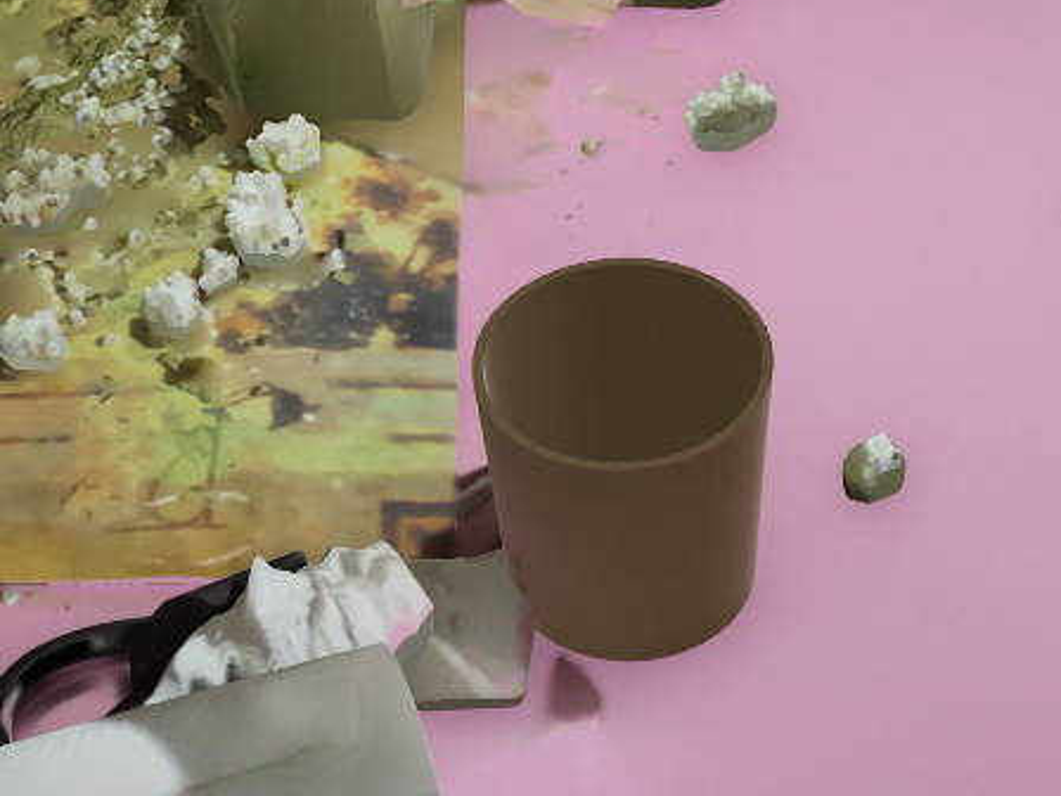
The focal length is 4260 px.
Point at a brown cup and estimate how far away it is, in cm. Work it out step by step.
Location: (607, 553)
Edges: (622, 258), (622, 660)
Size in pixels = 660 − 258 = 402 px
Real size ≈ 11.4 cm
Depth = focal length × real size / size in pixels = 4260 × 11.4 / 402 = 120.8 cm
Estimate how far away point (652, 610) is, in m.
1.20
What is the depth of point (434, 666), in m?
1.21
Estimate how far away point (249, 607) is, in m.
1.20
